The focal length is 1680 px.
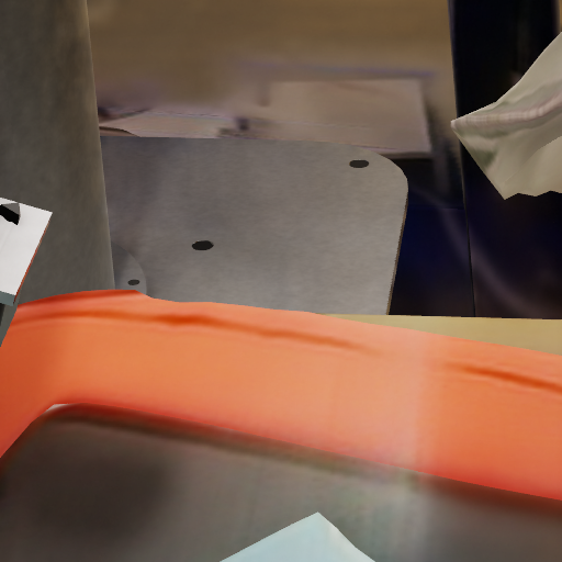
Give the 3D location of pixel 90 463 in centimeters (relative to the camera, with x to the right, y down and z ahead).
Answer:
(-4.2, 4.0, 37.1)

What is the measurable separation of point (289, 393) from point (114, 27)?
1233mm

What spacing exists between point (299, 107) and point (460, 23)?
9.95 inches

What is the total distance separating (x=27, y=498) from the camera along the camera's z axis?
0.363 m

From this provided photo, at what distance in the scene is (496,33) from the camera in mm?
1197

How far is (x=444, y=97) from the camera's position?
56.01 inches

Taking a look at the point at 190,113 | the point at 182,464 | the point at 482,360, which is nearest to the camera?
the point at 182,464

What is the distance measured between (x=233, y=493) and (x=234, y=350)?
5.3 centimetres

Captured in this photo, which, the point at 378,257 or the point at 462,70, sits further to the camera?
the point at 462,70

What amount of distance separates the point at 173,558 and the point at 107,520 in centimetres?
2.0

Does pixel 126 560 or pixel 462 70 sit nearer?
pixel 126 560

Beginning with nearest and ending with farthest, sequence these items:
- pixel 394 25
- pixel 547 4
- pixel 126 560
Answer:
pixel 126 560
pixel 547 4
pixel 394 25

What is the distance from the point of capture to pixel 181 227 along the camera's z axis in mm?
992

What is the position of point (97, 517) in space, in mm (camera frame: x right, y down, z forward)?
(-39, 50, 356)

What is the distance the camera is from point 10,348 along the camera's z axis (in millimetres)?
412

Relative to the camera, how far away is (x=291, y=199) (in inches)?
40.15

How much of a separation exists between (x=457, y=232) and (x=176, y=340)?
2.890 ft

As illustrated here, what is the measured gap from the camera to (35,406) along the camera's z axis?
1.288ft

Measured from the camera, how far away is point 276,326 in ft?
1.346

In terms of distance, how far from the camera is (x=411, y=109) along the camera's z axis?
140.7 cm

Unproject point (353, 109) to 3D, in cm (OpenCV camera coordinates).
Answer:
(6.1, -14.5, 141.3)

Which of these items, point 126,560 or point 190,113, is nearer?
point 126,560

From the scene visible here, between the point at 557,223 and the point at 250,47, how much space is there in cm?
40.2
